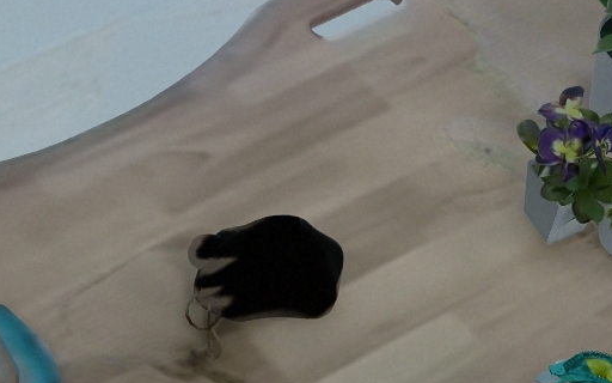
<question>In this picture, how far from the camera is the small black pouch at [294, 259]?
a: 1.79m
b: 3.00m
c: 0.64m
d: 1.07m</question>
<answer>b</answer>
<question>Please estimate how far point [275, 241] lies from the small black pouch at [294, 259].</question>
<answer>0.03m</answer>
<question>depth from camera for point [8, 315]
a: 0.45m
b: 1.58m
c: 2.98m
d: 0.84m</question>
<answer>c</answer>
<question>Depth to the purple flowers at [557, 165], please.
a: 3.08m
b: 4.36m</question>
<answer>a</answer>
